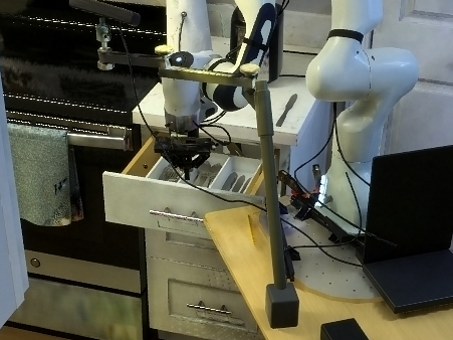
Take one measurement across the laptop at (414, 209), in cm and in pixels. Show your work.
Actual size ≈ 33.1 cm
Opposite edges: (407, 151), (427, 307)
Apparent size = √((427 − 407)² + (307 − 151)²) = 157 px
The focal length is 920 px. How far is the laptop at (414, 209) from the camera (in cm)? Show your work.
Depth = focal length × actual size ÷ apparent size = 920 × 33.1 ÷ 157 = 194.0 cm
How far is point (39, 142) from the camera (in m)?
2.72
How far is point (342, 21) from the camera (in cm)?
202.5
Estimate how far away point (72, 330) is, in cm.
320.1
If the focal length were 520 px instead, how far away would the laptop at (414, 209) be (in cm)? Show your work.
Depth = focal length × actual size ÷ apparent size = 520 × 33.1 ÷ 157 = 109.6 cm
